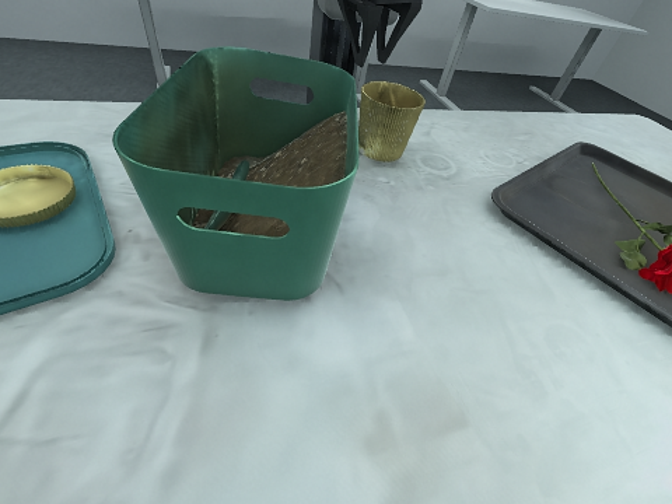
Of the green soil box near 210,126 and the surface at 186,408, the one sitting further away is the green soil box near 210,126.
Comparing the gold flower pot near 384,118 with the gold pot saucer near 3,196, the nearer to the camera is the gold pot saucer.
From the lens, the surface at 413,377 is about 11.2 in away.
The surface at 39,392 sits 9.6 in from the camera.
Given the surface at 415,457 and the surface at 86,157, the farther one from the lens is the surface at 86,157.
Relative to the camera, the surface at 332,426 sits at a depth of 9.9 in.
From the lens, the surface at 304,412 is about 10.0 in away.
